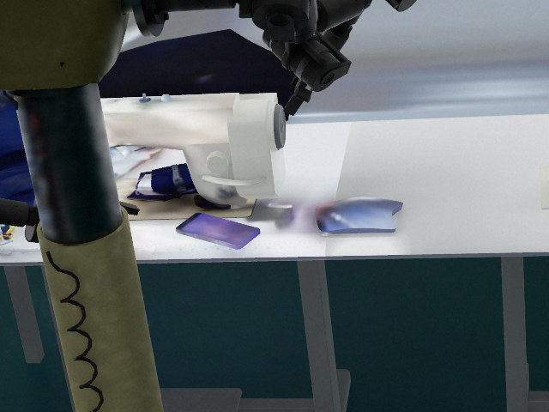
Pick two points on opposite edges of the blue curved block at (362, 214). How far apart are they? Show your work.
Physical size ≈ 15.5 cm
Edge pixels: (315, 216), (394, 213)
Apparent size = √((394 − 315)² + (216 − 213)²) = 79 px
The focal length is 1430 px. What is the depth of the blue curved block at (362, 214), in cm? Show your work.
Depth = focal length × physical size ÷ apparent size = 1430 × 15.5 ÷ 79 = 280.6 cm
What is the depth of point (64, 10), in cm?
213.2
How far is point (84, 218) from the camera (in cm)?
235.0
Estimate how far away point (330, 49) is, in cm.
246.4
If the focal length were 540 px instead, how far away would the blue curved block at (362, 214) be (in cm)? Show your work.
Depth = focal length × physical size ÷ apparent size = 540 × 15.5 ÷ 79 = 105.9 cm
